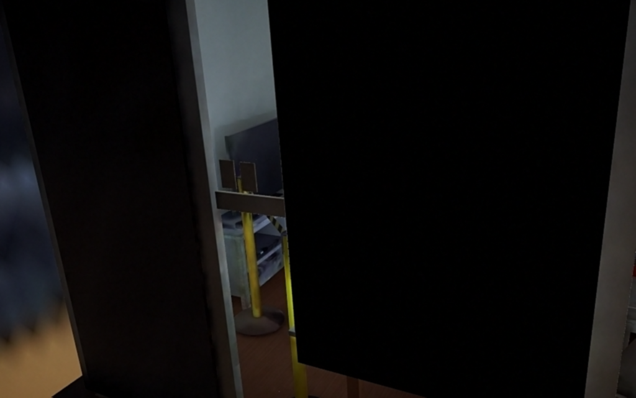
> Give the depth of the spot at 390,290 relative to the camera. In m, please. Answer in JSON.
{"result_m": 1.72}
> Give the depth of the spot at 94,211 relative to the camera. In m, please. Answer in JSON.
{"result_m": 2.45}
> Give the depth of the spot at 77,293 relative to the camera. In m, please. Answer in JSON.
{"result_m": 2.71}
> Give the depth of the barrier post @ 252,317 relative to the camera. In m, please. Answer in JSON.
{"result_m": 3.51}
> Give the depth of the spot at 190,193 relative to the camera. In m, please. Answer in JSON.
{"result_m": 2.14}
